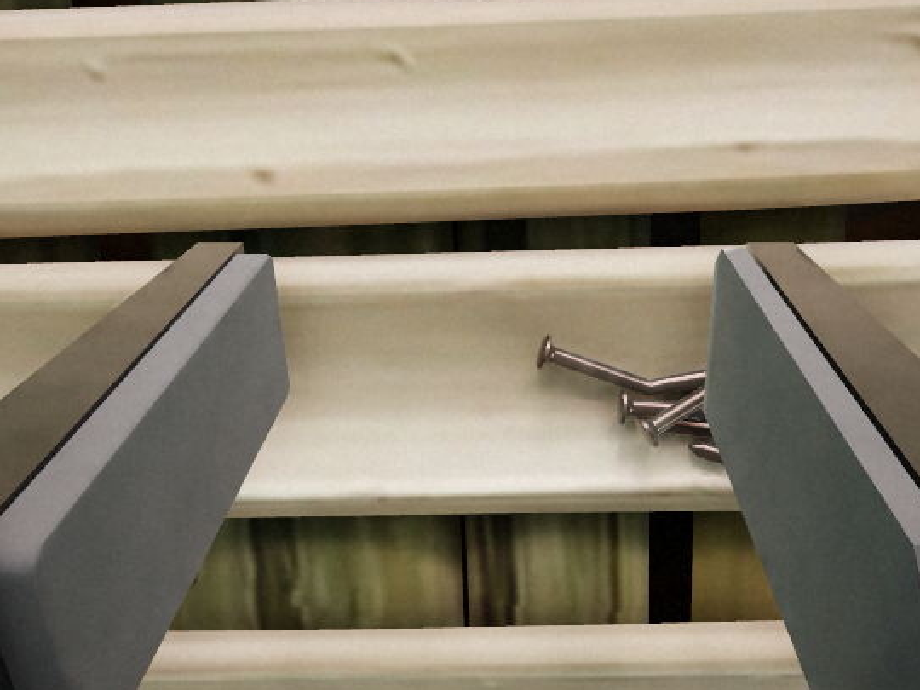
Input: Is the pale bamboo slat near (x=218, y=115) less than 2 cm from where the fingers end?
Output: No.
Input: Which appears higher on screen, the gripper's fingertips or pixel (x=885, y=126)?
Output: Pixel (x=885, y=126).
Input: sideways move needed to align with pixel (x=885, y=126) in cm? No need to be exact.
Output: Right by 4 cm.
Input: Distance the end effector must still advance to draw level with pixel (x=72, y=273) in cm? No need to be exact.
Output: 2 cm.
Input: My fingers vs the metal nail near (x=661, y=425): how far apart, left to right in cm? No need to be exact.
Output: Right by 2 cm.
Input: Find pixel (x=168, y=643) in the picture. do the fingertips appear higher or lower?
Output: Higher.
